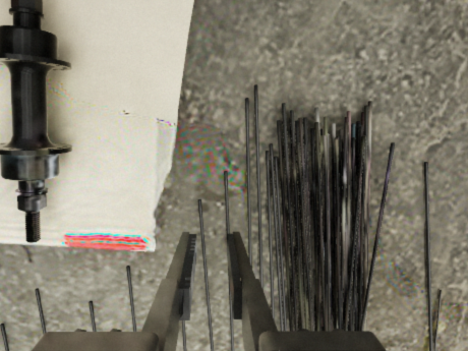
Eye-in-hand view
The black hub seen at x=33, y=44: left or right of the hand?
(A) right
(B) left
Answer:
B
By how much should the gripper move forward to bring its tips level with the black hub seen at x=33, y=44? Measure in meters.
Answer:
0.008 m
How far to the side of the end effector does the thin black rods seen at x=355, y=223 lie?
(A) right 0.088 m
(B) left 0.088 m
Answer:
A
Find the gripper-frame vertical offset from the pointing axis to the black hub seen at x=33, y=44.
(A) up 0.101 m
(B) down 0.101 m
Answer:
A
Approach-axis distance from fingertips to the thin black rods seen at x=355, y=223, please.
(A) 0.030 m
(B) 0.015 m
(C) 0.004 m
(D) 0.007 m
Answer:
A
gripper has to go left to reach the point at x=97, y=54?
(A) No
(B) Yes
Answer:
B
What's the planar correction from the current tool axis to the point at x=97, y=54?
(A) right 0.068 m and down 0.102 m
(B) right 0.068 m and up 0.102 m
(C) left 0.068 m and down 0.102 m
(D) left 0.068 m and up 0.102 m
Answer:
D
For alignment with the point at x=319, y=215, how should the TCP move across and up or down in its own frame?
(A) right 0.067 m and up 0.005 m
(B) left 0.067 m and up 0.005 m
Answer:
A
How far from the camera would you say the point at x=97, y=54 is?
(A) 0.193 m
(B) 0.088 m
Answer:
A
